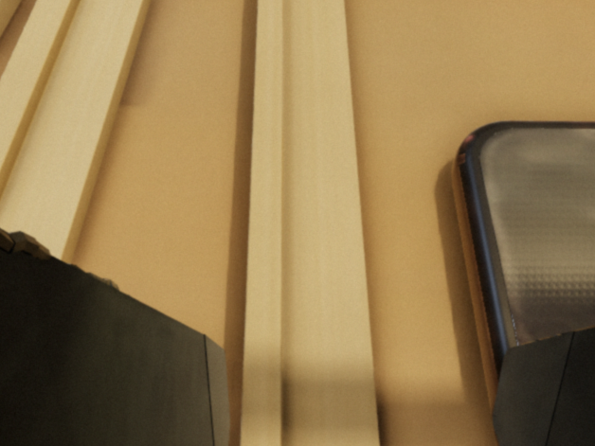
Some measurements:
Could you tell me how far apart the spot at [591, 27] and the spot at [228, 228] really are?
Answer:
Just about 4.2 in.
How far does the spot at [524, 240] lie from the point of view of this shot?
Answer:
About 4.7 in from the camera.
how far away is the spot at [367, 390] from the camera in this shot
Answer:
Maybe 4.2 in.
